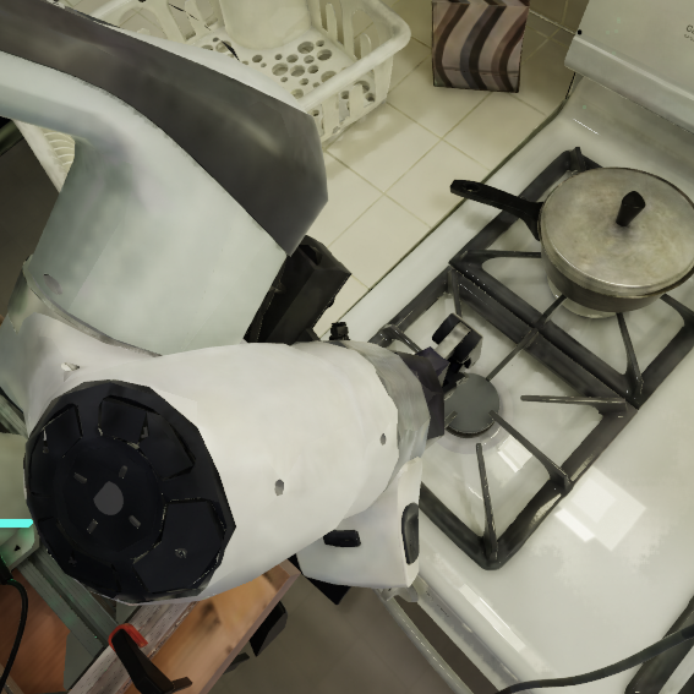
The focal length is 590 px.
Operator: What distance is the metal pot at x=597, y=300 from the camera at?
[A] 603 mm
[B] 334 mm
Robot: A
Operator: What distance is the silver pot lid at x=585, y=231 from the camera at?
[A] 1250 mm
[B] 586 mm
[C] 274 mm
[D] 129 mm
Robot: B
Operator: What distance is the striped tissue box at x=473, y=49 from the camera at?
[A] 1227 mm
[B] 2090 mm
[C] 720 mm
[D] 423 mm
Robot: C
Operator: What distance is the surface at x=604, y=250 from the camera at?
[A] 330 mm
[B] 997 mm
[C] 574 mm
Robot: C
